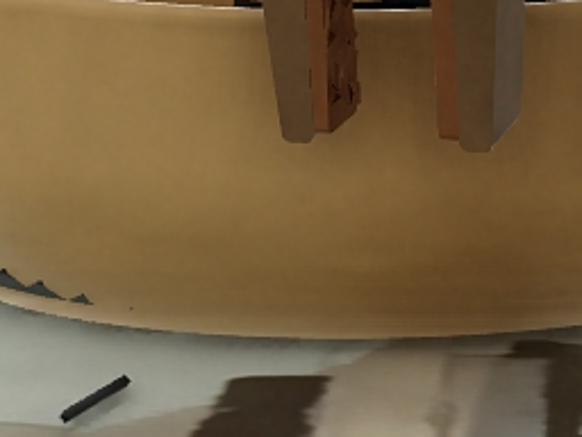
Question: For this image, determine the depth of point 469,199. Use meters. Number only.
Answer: 0.499

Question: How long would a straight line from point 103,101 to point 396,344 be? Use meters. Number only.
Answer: 0.052

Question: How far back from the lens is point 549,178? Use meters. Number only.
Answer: 0.502

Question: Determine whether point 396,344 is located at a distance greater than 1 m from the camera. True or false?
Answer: False

